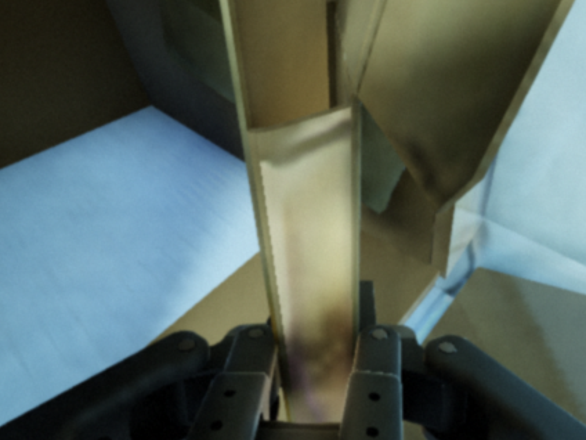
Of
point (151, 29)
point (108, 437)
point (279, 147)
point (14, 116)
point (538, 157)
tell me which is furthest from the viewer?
point (14, 116)

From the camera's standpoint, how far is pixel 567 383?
258 mm

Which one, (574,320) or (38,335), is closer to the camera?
(574,320)

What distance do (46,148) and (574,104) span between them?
0.70 meters

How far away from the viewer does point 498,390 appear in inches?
3.40

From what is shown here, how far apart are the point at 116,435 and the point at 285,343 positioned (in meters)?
0.04

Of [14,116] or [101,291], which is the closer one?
[101,291]

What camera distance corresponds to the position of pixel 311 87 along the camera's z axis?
0.477 ft

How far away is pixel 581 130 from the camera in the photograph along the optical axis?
28.5 centimetres

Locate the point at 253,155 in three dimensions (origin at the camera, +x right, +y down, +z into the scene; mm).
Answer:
(-7, -13, 80)

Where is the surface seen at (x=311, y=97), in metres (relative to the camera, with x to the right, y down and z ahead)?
(0.008, -0.047, 0.146)

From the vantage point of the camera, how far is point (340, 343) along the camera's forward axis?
11.8 cm

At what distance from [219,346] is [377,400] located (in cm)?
5.6

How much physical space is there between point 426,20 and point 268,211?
49 millimetres

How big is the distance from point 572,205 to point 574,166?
41mm

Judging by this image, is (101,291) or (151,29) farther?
(151,29)

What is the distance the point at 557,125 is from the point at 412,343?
285 mm

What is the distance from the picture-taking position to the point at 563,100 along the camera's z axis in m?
0.28

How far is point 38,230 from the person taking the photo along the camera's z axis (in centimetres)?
52.5

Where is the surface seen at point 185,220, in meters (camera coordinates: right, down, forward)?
(-0.127, -0.001, 0.508)

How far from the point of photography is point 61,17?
1.919 feet

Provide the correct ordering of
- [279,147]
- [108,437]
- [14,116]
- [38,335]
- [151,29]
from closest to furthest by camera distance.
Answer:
[279,147]
[108,437]
[38,335]
[151,29]
[14,116]

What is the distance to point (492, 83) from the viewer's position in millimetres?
48
